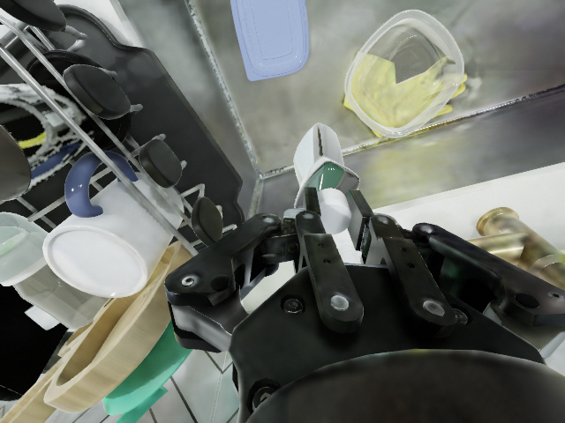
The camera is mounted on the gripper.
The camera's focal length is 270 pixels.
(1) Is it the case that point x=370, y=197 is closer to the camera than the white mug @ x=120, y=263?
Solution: no
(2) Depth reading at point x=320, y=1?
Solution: 17 inches
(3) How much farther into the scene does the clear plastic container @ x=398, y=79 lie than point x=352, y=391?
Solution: 17 inches
